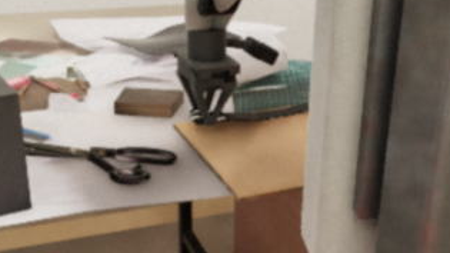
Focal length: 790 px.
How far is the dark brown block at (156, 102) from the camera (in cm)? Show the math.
Real size ~ 10.2 cm
Edges: (115, 100), (181, 104)
Size in pixels = sqrt((181 - 115)**2 + (104 - 100)**2) = 66 px
Distance = focal length * real size / size in pixels = 790 * 10.2 / 66 = 122.1 cm
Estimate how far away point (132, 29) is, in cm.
157.6
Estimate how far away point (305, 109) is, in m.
1.270
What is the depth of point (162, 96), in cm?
126.3
